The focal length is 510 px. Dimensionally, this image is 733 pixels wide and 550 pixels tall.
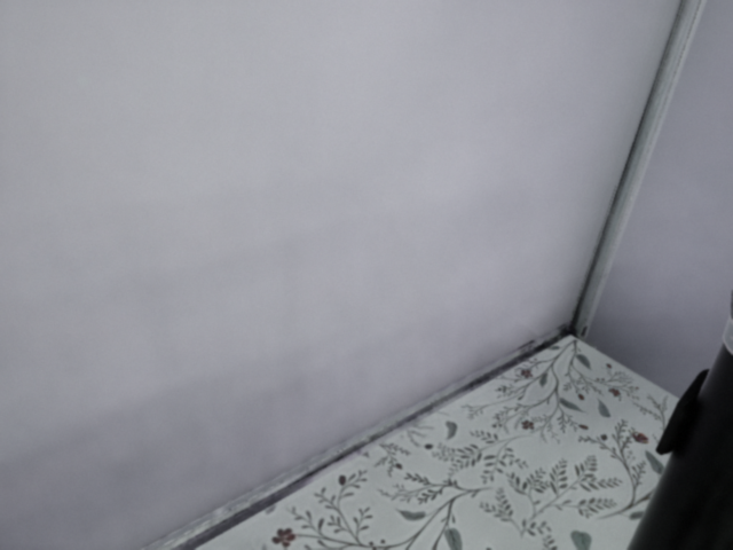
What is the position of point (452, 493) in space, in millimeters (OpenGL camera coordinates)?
(87, -219, -506)

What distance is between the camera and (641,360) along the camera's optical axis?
749 mm

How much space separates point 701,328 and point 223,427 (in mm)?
612

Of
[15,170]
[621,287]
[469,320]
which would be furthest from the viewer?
[621,287]

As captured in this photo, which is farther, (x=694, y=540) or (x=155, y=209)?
(x=155, y=209)

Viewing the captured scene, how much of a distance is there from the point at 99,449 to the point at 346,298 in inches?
9.04

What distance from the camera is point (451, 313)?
58.2cm

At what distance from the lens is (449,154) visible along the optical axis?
1.507 feet

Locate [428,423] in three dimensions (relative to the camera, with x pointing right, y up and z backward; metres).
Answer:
(0.072, -0.172, -0.584)

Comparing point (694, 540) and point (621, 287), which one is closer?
point (694, 540)

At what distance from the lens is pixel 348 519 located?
476mm

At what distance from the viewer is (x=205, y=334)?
0.39m

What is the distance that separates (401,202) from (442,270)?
114 millimetres

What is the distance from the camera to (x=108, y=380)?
35.8 centimetres

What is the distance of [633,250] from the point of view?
71.4cm

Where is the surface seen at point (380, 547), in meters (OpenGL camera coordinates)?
(0.013, -0.245, -0.455)

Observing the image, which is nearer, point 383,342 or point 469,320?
point 383,342

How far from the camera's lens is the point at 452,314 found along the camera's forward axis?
0.58m

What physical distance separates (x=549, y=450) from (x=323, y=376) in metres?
0.27

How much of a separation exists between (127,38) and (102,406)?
24.8 cm

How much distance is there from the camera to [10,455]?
1.113 ft

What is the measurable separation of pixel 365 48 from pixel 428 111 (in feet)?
0.28

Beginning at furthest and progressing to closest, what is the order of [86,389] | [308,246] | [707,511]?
[308,246]
[86,389]
[707,511]
